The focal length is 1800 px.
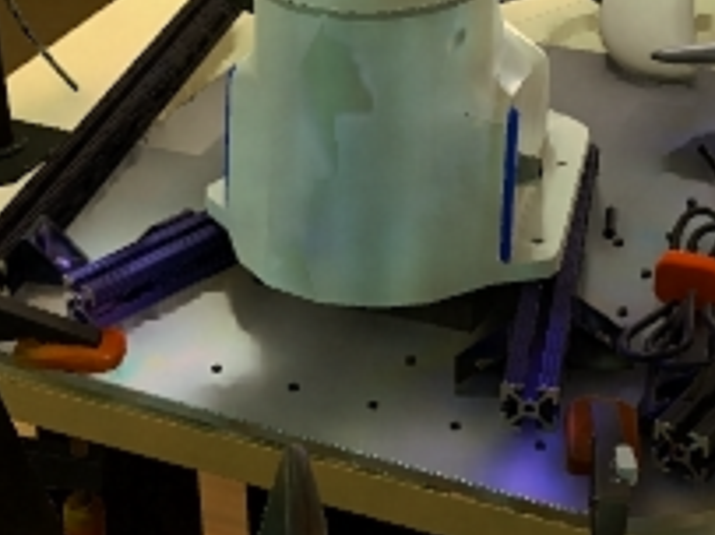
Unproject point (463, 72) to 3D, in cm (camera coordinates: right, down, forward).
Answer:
(4.7, -8.8, 82.0)

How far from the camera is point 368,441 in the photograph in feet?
2.643

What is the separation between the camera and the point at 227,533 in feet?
7.074

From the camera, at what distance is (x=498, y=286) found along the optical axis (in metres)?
0.902

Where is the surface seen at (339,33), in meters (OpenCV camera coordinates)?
(-0.008, -0.103, 0.797)

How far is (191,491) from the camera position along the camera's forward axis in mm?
1002

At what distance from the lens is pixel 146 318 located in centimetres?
90.2

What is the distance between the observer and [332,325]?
2.928 feet

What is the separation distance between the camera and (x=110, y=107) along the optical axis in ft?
3.507

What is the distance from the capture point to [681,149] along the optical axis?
1.051 meters

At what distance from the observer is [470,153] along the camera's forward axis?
83.4cm

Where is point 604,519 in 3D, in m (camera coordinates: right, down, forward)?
(0.094, 0.097, 0.708)
